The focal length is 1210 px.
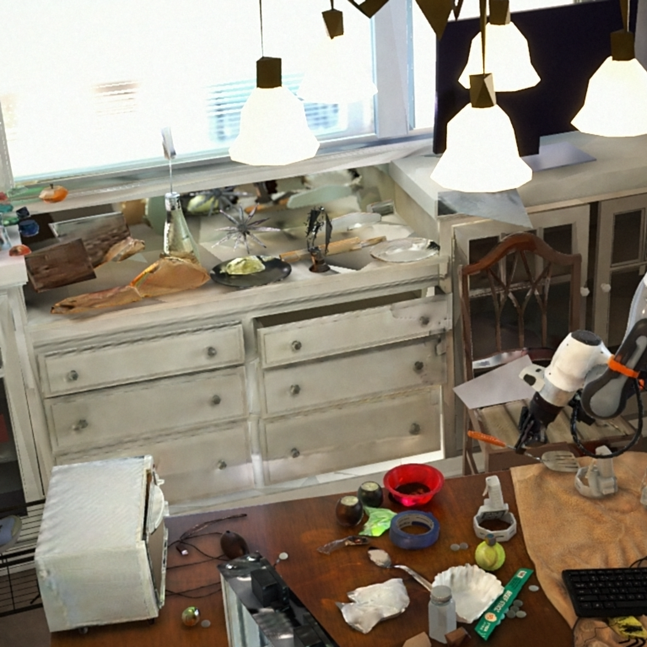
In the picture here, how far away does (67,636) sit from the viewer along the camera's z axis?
2507mm

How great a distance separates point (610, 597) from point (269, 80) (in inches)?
52.27

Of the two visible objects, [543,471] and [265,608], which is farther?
[543,471]

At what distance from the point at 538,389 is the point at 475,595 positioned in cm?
52.3

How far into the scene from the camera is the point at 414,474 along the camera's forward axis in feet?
9.613

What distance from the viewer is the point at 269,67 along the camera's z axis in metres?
1.770

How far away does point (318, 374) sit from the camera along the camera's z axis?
3.981m

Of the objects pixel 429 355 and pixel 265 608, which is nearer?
pixel 265 608

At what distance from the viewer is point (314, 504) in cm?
288.8

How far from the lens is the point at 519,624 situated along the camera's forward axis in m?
2.465

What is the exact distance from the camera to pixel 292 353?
385.6 cm

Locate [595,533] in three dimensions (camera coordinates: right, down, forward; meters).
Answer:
(0.612, 0.472, 2.713)

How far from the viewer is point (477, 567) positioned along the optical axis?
8.418ft

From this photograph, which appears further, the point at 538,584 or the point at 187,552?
the point at 187,552

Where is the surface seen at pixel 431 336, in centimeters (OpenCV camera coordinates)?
(36.2, 4.2, 404.8)

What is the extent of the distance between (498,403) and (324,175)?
1.008 metres

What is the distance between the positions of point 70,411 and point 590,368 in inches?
69.81
